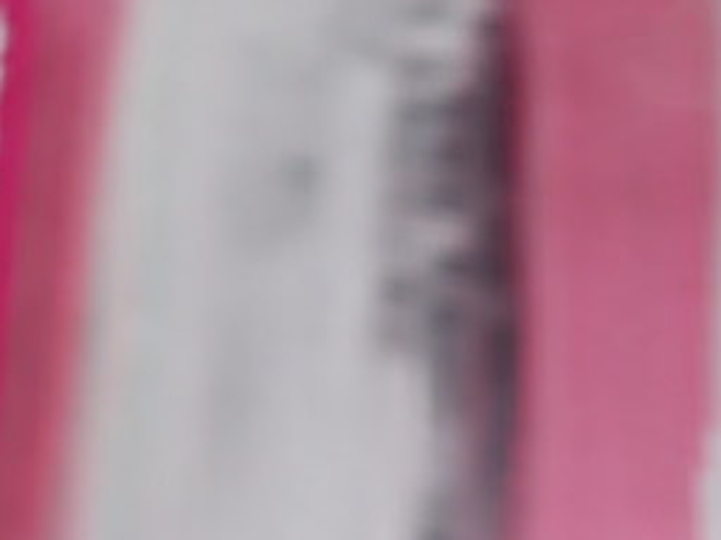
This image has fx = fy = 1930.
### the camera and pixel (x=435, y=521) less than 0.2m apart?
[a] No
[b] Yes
b

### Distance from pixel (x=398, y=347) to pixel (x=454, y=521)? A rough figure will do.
0.01m

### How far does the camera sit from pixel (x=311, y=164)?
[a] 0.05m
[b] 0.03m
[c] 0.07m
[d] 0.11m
d

